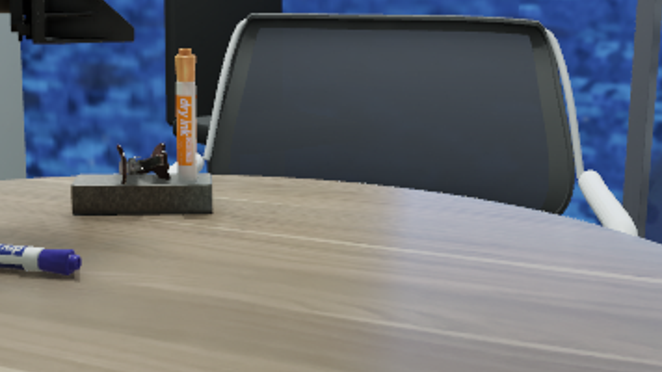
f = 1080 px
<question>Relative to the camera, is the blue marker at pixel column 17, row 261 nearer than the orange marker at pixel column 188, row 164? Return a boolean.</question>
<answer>true</answer>
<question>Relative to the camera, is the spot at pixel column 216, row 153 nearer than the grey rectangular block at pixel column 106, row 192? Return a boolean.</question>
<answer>false</answer>
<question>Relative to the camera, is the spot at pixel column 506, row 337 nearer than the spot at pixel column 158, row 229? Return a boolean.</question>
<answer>true</answer>
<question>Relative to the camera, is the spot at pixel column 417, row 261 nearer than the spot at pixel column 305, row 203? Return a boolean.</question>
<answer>true</answer>
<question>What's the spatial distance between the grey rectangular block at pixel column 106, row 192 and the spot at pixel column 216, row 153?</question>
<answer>51 cm</answer>
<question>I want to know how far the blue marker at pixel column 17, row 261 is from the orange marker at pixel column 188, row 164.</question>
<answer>Looks like 23 cm.</answer>
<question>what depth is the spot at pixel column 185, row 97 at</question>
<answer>Around 96 cm.</answer>
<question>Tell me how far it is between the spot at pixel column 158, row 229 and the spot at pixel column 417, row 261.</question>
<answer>I'd say 23 cm.</answer>
